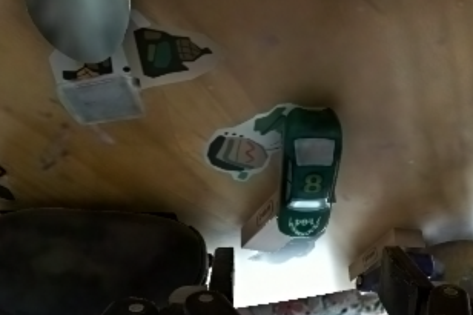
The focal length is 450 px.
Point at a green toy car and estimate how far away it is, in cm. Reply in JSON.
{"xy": [306, 191], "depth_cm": 19.6}
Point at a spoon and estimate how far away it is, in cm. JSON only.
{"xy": [86, 0], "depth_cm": 12.9}
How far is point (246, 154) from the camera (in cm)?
21.9
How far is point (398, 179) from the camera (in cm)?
23.9
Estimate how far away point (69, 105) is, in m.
0.185
